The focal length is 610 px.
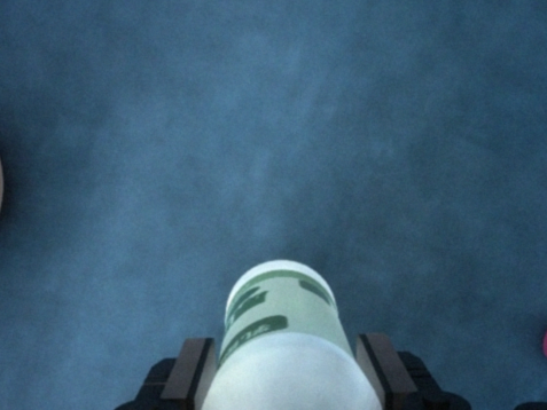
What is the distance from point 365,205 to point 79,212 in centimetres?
11.1

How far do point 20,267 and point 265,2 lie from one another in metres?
0.140

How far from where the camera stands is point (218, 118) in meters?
0.236

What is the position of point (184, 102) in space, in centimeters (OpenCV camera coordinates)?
(-3.4, -3.9, 23.6)

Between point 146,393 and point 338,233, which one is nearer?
point 146,393

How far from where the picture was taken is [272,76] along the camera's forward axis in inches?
9.22

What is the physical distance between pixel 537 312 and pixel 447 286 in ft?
0.122

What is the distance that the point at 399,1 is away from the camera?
230mm

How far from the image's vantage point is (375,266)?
240 millimetres

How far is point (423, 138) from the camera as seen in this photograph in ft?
0.771

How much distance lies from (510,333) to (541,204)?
5.3 cm

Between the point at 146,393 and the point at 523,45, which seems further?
the point at 523,45

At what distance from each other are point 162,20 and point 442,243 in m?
0.137

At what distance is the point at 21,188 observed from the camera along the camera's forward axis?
0.240 meters

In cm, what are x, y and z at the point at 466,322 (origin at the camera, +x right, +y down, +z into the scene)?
(7.6, 4.7, 24.2)

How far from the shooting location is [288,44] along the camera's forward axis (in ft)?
0.764

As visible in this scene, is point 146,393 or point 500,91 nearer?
point 146,393

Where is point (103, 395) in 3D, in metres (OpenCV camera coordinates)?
(-0.068, 0.076, 0.248)

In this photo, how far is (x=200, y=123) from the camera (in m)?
0.237

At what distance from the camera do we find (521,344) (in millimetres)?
242

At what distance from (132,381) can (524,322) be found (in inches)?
6.21
